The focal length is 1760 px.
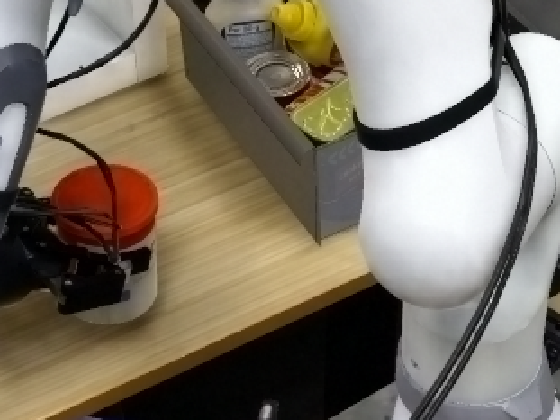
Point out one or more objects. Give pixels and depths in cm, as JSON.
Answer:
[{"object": "grey bin", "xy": [299, 173], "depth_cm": 162.7}]

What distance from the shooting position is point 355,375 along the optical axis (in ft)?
7.433

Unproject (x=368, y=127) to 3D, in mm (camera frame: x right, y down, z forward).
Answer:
(60, -56, 1196)

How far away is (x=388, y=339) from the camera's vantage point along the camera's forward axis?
7.376ft

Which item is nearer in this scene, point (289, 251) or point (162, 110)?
point (289, 251)

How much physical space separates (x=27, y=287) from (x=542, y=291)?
42.0cm

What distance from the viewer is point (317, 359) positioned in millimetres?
2707

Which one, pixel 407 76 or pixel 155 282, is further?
pixel 155 282

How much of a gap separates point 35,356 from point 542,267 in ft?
1.593

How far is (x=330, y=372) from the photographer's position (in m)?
2.334

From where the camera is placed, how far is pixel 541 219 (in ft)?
4.206

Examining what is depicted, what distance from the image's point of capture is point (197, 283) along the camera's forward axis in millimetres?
1616

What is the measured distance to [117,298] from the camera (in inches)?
57.49

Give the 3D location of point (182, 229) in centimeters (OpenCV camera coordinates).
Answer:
(-9.2, 1.9, 166.9)

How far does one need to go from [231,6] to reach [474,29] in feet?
1.839

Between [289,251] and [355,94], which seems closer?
[355,94]

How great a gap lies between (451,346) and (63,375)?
388 millimetres

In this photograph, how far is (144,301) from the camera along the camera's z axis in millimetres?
1543
